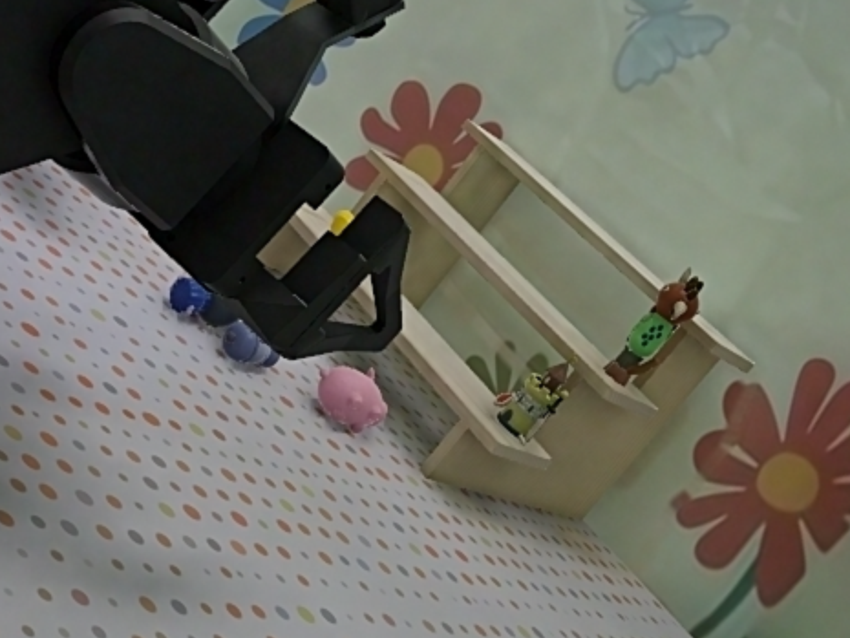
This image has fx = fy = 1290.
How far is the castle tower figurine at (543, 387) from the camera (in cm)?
81.3
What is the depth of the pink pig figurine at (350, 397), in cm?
81.4
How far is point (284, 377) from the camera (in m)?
0.777
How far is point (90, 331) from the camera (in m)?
0.643
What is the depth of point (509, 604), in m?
0.713
